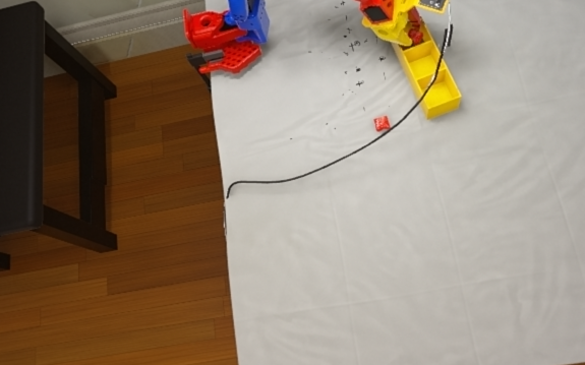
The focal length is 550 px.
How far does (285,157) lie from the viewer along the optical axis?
0.828 m

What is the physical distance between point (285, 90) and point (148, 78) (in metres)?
1.081

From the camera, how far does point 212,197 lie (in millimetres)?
1645

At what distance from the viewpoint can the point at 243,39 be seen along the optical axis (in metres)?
0.854

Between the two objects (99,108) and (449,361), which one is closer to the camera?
(449,361)

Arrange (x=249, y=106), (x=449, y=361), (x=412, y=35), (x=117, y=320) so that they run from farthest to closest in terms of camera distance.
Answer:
(x=117, y=320) → (x=249, y=106) → (x=412, y=35) → (x=449, y=361)

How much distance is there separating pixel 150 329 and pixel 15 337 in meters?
0.429

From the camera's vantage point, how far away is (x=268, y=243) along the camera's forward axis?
0.793m

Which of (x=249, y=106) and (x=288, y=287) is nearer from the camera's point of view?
(x=288, y=287)

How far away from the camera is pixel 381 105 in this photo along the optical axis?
32.42 inches

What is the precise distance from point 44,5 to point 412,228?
52.59 inches

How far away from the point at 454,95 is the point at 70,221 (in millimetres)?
1058

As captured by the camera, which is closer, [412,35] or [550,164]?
[550,164]

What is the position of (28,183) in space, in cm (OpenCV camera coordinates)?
(-60.4, 0.2, 124.7)

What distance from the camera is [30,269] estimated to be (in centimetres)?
168.8

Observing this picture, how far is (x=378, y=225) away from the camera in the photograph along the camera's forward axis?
0.771 m

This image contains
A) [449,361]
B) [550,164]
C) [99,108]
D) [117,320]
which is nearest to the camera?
[449,361]

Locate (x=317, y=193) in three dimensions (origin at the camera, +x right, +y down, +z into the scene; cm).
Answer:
(3.7, 1.6, 80.1)

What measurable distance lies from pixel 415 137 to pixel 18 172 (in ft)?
3.075

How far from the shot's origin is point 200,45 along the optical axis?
836 mm

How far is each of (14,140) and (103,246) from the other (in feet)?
1.398

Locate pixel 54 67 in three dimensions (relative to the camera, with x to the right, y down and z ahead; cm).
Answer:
(-80.8, -39.0, 184.5)

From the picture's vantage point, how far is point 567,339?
0.686 metres
